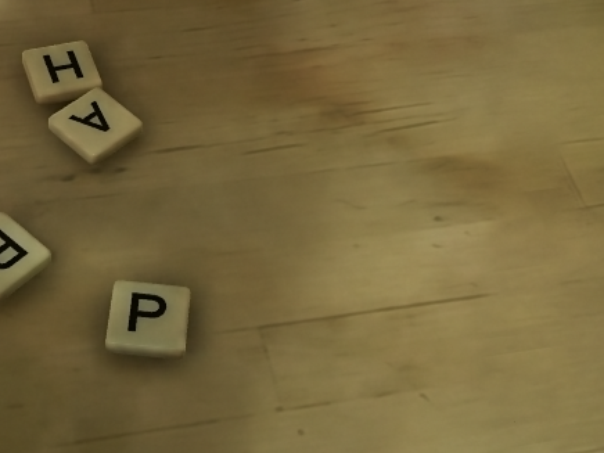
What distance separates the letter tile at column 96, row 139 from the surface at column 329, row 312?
79 mm
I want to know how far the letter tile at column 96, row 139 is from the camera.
332 mm
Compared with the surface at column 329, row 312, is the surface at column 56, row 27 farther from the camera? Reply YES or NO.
YES
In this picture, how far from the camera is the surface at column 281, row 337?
309 mm
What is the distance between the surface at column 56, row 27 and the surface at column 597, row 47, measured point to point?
168 mm
